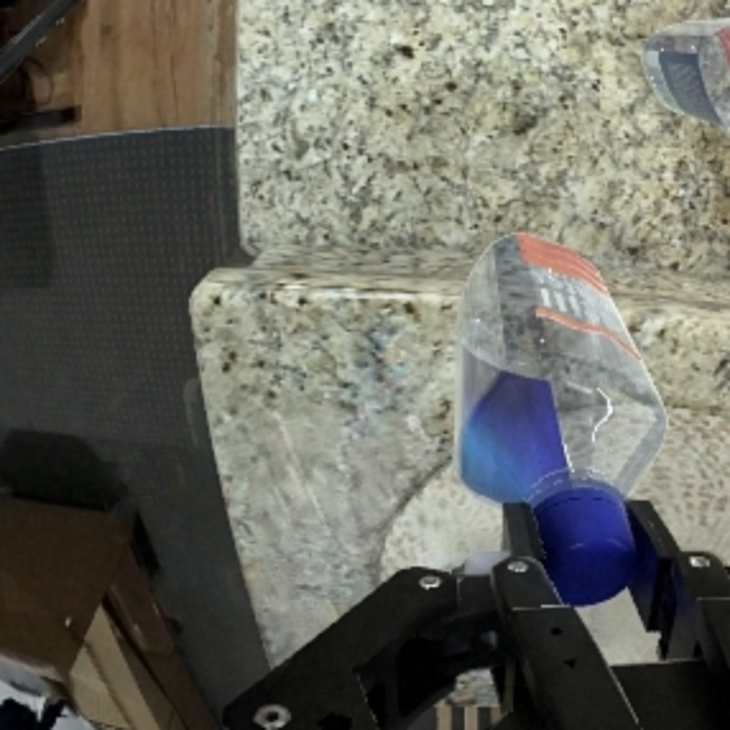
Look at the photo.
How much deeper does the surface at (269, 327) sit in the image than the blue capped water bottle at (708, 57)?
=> 135 mm
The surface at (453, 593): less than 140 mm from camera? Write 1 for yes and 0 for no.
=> 1
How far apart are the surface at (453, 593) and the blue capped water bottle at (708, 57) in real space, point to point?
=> 301 mm
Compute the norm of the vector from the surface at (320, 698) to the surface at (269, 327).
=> 317 mm
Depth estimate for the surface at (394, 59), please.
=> 394 mm
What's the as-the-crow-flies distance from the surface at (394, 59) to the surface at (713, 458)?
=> 383 mm
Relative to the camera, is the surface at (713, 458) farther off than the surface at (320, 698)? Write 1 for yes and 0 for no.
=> 1
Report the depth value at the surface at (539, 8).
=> 358 mm
